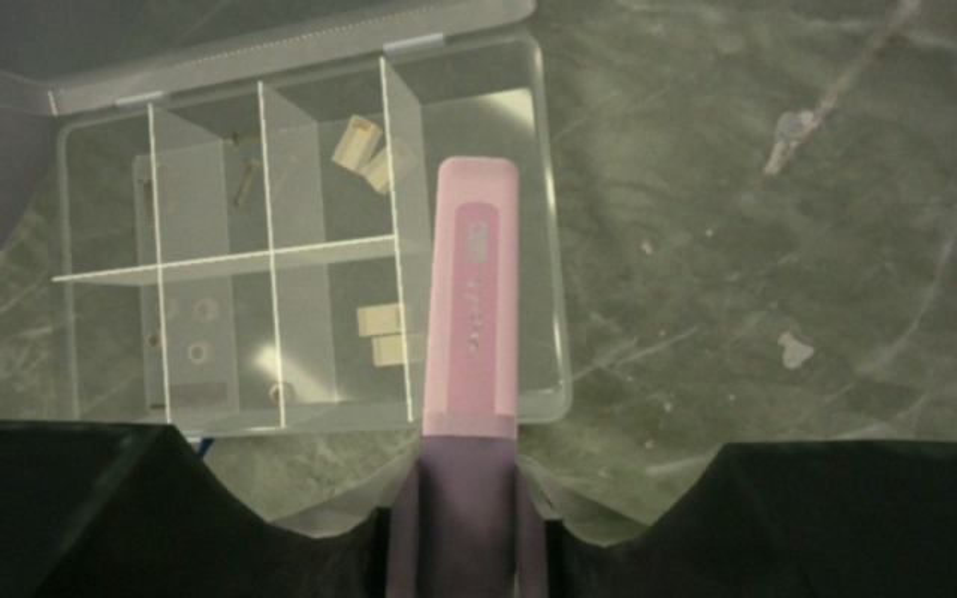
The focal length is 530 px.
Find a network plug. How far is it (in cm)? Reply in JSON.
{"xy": [358, 154], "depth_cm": 21.8}
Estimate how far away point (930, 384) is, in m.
0.18
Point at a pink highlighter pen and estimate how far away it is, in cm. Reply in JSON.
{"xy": [465, 296], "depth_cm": 13.8}
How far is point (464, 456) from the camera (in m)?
0.13
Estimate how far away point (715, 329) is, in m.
0.20
